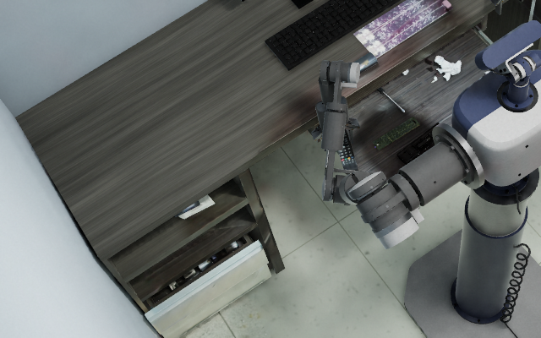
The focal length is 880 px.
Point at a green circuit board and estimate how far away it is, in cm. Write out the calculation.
Position in the image: (399, 131)
Endpoints: (374, 147), (416, 120)
Size in pixels = √((416 − 374)² + (147 − 120)²) = 50 px
Physical size ≈ 15.8 cm
Depth = focal length × physical size ÷ size in pixels = 880 × 15.8 ÷ 50 = 278.1 cm
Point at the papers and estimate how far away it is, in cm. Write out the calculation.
Position in the image: (205, 201)
Endpoints: (180, 217), (211, 198)
Size in pixels = √((211 − 180)² + (217 − 198)²) = 36 px
Physical size ≈ 11.6 cm
Depth = focal length × physical size ÷ size in pixels = 880 × 11.6 ÷ 36 = 283.6 cm
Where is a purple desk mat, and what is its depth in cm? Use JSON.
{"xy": [385, 33], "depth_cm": 278.8}
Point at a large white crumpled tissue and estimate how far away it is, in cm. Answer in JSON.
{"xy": [445, 67], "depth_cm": 280.3}
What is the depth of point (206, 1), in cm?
295.6
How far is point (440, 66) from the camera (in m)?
2.833
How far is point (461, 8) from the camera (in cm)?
279.3
